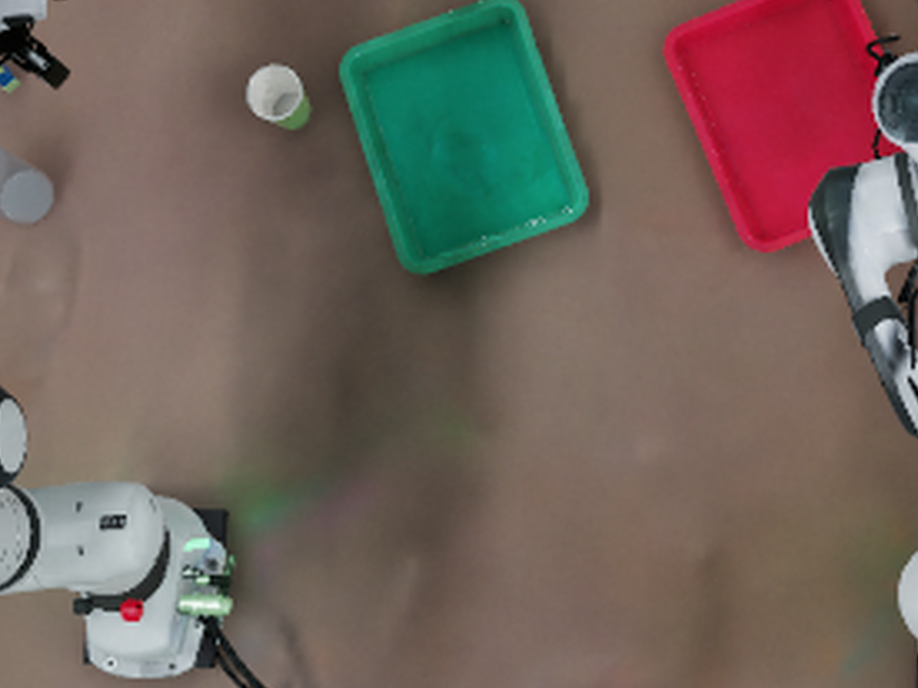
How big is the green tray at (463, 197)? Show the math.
Physical size ≈ 33.0 cm
Edge pixels: (422, 22), (501, 248)
Apparent size = √((501 - 422)² + (248 - 22)²) = 239 px
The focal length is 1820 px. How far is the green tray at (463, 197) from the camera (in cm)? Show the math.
Depth = focal length × physical size / apparent size = 1820 × 33.0 / 239 = 251.3 cm
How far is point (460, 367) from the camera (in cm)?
235.4
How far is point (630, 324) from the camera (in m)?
2.346
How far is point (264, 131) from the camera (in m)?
2.451
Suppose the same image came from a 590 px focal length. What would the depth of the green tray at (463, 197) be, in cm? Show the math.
Depth = focal length × physical size / apparent size = 590 × 33.0 / 239 = 81.5 cm
